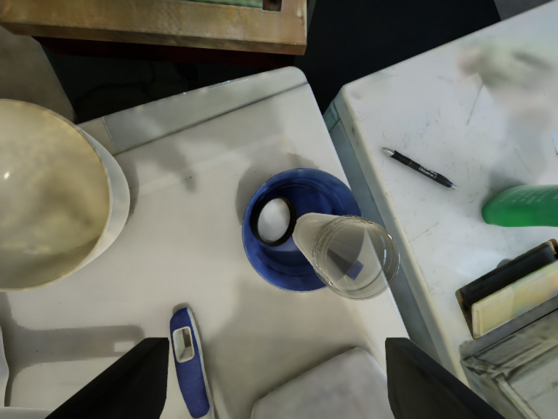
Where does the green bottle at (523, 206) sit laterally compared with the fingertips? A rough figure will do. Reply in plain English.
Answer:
The left/right displacement of the green bottle at (523, 206) relative to the tool tip is 37 cm right.
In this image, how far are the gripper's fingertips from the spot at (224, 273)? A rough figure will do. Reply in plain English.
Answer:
The straight-line distance between the gripper tips and the spot at (224, 273) is 15 cm.
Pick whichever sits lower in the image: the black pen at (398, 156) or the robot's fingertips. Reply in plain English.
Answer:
In the image, the robot's fingertips appear lower than the black pen at (398, 156).
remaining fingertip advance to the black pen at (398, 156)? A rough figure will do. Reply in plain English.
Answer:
Moving straight along its axis, the tool tip reaches the level of the black pen at (398, 156) after 20 cm.
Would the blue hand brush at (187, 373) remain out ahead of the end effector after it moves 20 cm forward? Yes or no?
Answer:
No
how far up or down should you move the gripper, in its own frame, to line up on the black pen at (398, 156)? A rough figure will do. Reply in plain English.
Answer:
The tool-frame vertical offset from the gripper line to the black pen at (398, 156) comes out to 16 cm up.
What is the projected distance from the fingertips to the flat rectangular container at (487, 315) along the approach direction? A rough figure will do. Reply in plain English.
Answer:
The along-axis distance from the fingertips to the flat rectangular container at (487, 315) works out to 24 cm.
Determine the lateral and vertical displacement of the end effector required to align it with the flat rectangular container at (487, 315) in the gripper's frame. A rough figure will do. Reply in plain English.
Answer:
Aligning the claw with the flat rectangular container at (487, 315) in the end effector's frame takes 35 cm right and 10 cm down.
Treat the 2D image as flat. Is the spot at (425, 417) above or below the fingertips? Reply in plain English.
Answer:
The spot at (425, 417) appears below the fingertips in the 2D image.
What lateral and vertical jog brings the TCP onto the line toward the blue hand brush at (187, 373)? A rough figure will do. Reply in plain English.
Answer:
To face the blue hand brush at (187, 373) head-on, the hand should translate 9 cm left and 10 cm down.
